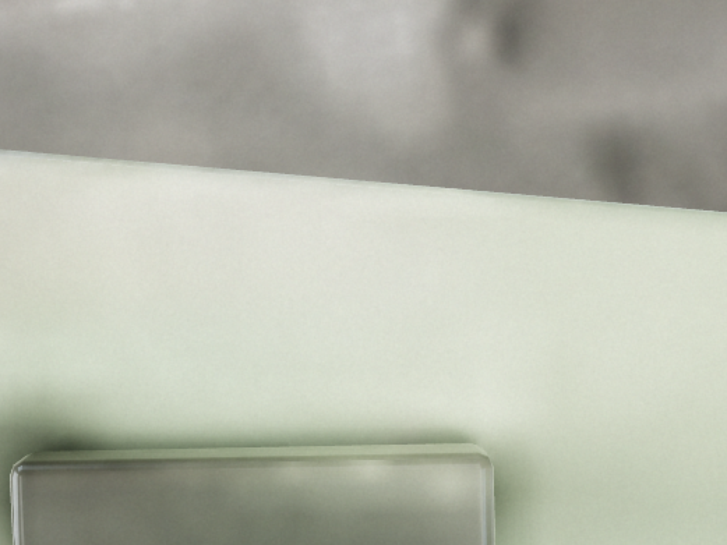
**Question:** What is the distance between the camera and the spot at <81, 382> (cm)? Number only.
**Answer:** 21.0

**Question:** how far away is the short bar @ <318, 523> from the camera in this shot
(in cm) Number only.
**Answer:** 19.9

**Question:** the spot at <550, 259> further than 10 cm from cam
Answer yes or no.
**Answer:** Yes

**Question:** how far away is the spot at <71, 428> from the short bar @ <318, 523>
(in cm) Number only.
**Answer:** 3.7

